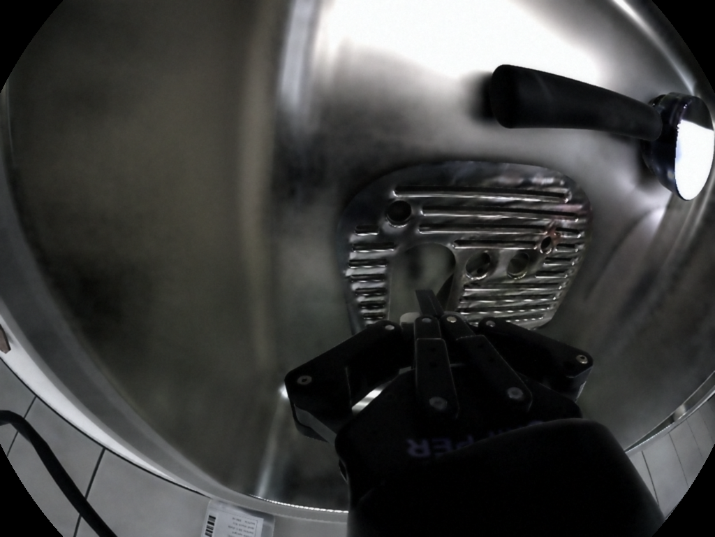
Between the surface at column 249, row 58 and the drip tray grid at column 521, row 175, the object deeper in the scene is the drip tray grid at column 521, row 175.
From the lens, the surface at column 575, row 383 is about 7.6 centimeters away.
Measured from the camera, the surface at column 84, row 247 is 3.7 centimeters away.
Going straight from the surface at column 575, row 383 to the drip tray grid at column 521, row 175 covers 10.6 centimeters.
